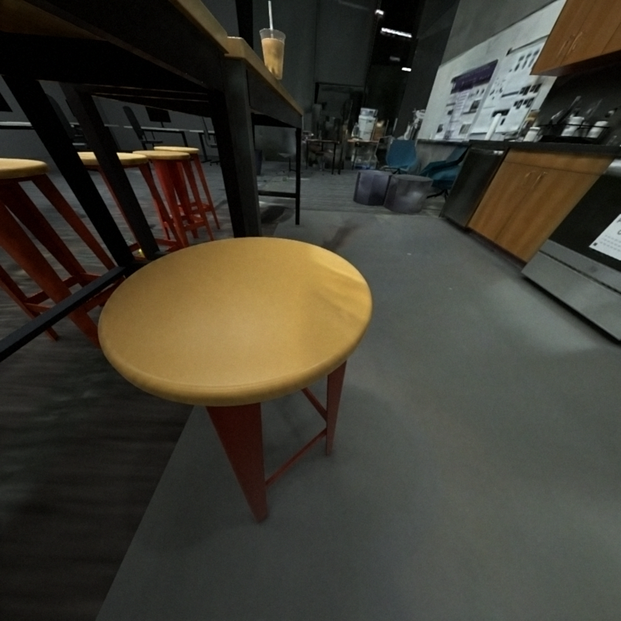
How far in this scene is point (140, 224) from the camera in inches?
34.79

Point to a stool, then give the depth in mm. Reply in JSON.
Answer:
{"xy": [13, 234], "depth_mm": 672}

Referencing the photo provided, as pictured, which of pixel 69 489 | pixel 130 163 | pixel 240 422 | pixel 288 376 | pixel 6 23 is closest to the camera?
pixel 288 376

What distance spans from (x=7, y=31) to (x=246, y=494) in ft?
4.000

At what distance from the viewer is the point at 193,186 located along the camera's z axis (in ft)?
5.136

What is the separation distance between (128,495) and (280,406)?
0.500m

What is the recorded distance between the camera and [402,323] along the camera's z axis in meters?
1.217

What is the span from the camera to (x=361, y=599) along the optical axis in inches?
19.14

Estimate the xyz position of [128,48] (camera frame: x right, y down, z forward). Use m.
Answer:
(-0.249, -0.359, 0.276)

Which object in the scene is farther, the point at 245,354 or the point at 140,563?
the point at 140,563

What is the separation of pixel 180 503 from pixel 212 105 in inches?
44.75

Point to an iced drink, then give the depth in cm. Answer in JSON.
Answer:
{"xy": [268, 42], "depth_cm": 78.2}

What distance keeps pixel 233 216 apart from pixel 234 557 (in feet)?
3.321

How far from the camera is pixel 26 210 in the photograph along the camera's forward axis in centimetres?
84.1

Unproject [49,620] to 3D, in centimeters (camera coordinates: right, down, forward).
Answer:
(-57.9, 68.8, 44.7)

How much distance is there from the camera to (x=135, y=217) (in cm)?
85.8

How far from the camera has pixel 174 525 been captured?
1.843ft

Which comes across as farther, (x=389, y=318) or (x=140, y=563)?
(x=389, y=318)

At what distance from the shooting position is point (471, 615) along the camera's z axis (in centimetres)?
47.7
